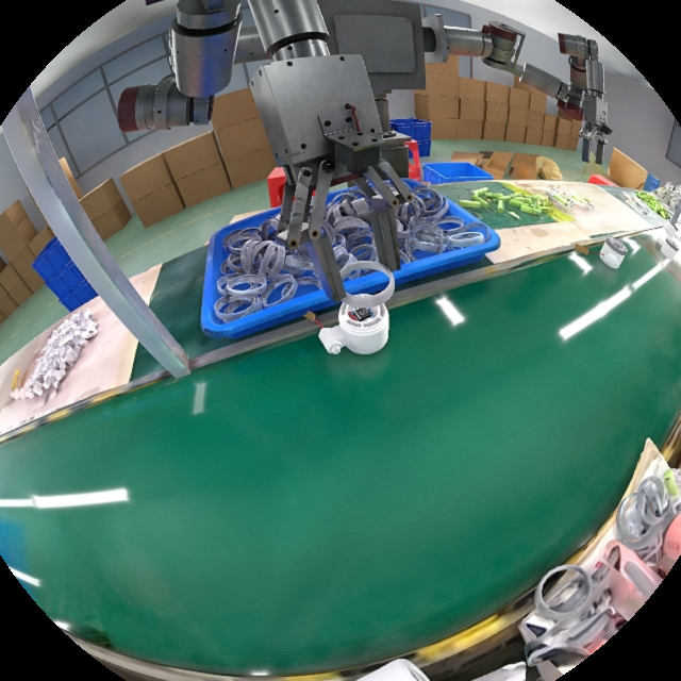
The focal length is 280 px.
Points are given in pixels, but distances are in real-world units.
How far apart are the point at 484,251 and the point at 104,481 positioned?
64.5 centimetres

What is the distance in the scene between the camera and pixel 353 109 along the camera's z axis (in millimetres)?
151

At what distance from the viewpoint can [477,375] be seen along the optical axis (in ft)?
0.98

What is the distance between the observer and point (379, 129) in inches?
6.88

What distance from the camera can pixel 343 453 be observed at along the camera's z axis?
26.6 cm

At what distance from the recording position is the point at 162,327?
0.990 feet

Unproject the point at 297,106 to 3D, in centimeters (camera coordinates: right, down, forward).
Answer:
(-2.9, -15.9, 14.0)

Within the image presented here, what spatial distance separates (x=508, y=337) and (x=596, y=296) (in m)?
0.25

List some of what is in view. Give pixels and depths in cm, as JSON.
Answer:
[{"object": "grey metal post", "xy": [87, 244], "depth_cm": 17.2}, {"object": "plastic ring", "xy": [353, 301], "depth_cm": 25.2}, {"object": "white round housing", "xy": [372, 336], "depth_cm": 30.4}]

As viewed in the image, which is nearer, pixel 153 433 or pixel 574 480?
pixel 574 480

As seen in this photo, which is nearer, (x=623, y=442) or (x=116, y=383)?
(x=623, y=442)

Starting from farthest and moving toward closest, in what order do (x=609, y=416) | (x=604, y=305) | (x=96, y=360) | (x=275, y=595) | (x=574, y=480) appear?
(x=96, y=360), (x=604, y=305), (x=609, y=416), (x=574, y=480), (x=275, y=595)

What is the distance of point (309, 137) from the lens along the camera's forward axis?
0.512ft

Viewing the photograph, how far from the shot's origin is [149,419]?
0.31 meters

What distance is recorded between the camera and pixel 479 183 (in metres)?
0.61

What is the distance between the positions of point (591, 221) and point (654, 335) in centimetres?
39.5

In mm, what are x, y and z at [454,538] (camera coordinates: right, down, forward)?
(107, 185, 197)

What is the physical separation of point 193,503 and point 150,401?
0.17 m
